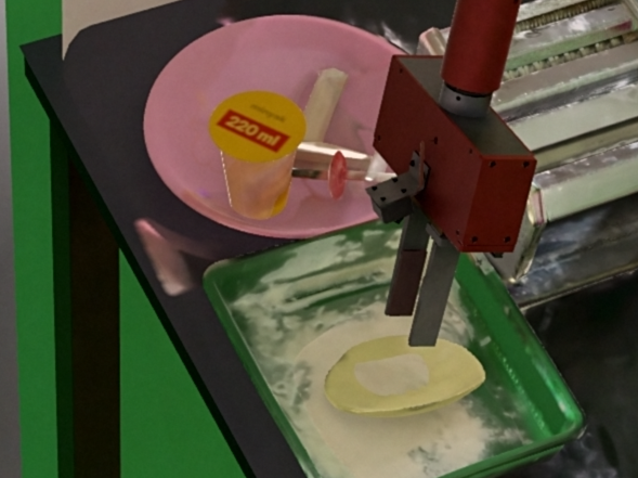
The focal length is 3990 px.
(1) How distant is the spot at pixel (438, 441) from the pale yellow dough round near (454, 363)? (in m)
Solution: approximately 0.07 meters
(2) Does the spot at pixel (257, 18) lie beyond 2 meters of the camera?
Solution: yes
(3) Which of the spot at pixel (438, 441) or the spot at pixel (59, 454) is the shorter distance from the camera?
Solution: the spot at pixel (438, 441)
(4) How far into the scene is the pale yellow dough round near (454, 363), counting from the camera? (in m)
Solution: approximately 2.95 meters
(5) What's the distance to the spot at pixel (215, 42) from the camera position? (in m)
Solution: approximately 3.13 meters
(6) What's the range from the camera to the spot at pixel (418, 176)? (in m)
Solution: approximately 2.82 meters
